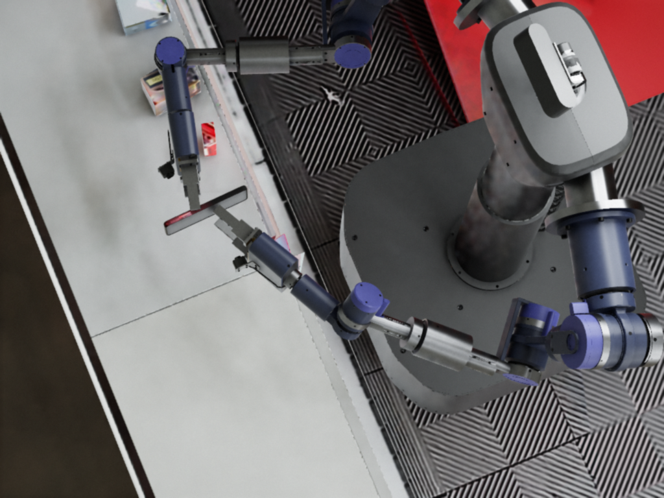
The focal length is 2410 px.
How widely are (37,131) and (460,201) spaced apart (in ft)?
3.68

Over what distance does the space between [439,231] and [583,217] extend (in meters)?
1.30

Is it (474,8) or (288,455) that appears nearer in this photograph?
(474,8)

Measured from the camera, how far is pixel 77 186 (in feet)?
15.51

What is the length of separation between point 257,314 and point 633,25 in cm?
163.2

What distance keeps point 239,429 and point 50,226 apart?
1.789 feet

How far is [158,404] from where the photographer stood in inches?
182.59

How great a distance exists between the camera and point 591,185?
4179 mm

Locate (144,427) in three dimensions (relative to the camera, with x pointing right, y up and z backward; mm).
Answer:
(-360, -343, -4627)

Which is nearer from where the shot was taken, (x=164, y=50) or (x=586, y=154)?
(x=586, y=154)

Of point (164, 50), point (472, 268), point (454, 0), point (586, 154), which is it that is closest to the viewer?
point (586, 154)

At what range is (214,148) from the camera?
4701 mm

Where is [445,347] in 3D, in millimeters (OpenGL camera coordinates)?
(208, -182, -4441)

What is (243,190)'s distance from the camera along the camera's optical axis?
4467 mm

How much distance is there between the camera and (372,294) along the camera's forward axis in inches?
173.12

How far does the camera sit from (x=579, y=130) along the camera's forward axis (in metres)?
4.13

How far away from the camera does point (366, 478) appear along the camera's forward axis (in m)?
4.62
